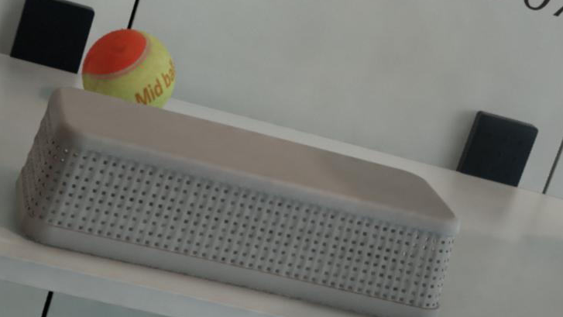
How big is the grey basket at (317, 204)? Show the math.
Actual size ≈ 23.9 cm
Edges: (27, 157), (448, 260)
Apparent size = √((448 - 27)² + (260 - 157)²) = 433 px
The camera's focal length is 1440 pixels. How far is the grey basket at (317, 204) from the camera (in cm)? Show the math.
Distance from the camera = focal length × actual size / apparent size = 1440 × 23.9 / 433 = 79.5 cm
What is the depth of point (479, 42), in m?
1.173
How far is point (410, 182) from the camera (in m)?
0.855
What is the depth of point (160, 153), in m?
0.754
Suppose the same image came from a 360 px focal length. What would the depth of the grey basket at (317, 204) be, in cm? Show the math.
Distance from the camera = focal length × actual size / apparent size = 360 × 23.9 / 433 = 19.9 cm
